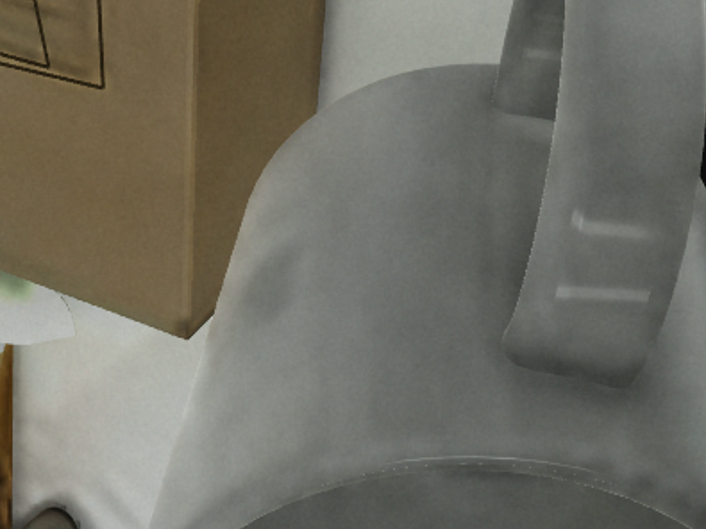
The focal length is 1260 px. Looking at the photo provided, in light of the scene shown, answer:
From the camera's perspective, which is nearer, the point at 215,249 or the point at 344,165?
the point at 344,165

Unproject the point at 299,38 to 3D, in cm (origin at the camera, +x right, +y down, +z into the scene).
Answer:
(-1.6, -6.7, 37.4)

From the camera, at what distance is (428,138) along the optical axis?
0.573 ft

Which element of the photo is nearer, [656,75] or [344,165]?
[656,75]

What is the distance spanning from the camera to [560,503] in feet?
0.726

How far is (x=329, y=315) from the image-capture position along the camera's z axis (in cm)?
14.4

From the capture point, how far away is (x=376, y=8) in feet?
1.249

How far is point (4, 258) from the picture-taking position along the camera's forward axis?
1.259 ft

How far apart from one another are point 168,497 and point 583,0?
7.0cm

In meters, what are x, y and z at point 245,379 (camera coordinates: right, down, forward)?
(-0.012, 0.013, 0.144)

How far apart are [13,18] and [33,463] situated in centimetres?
27.8

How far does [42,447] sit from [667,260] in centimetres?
47.3

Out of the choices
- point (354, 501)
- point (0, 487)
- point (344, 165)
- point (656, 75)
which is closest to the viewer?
point (656, 75)

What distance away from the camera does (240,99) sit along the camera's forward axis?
350 millimetres

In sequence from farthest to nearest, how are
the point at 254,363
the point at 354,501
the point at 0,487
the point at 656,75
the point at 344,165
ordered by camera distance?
the point at 0,487, the point at 354,501, the point at 344,165, the point at 254,363, the point at 656,75

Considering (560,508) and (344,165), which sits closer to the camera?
(344,165)

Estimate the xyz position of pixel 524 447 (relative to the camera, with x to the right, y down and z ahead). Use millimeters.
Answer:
(16, 17, 119)

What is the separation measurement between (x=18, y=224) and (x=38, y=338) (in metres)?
0.091

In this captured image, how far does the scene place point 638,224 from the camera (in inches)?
4.66

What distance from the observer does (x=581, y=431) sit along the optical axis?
0.121 metres

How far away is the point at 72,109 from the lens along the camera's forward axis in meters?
0.343

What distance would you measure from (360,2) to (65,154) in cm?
9.9
